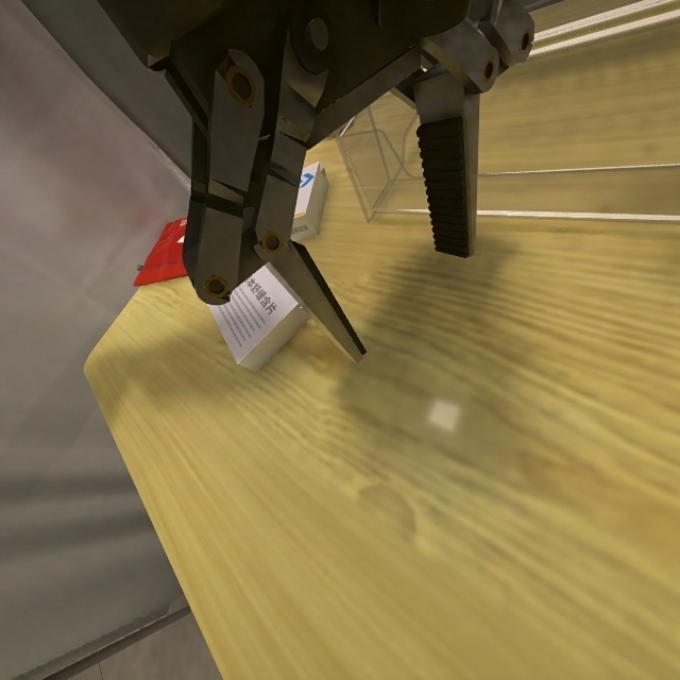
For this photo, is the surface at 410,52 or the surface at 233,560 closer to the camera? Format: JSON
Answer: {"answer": "surface at 410,52"}
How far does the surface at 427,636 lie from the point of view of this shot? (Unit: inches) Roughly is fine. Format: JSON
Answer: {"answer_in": 4}
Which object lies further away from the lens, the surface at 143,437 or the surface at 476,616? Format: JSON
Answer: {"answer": "surface at 143,437"}
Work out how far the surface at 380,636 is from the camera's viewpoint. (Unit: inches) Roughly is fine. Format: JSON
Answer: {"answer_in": 4}
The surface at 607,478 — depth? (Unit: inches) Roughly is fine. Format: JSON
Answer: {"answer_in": 4}
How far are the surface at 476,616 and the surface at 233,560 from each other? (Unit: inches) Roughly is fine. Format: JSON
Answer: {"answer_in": 5}
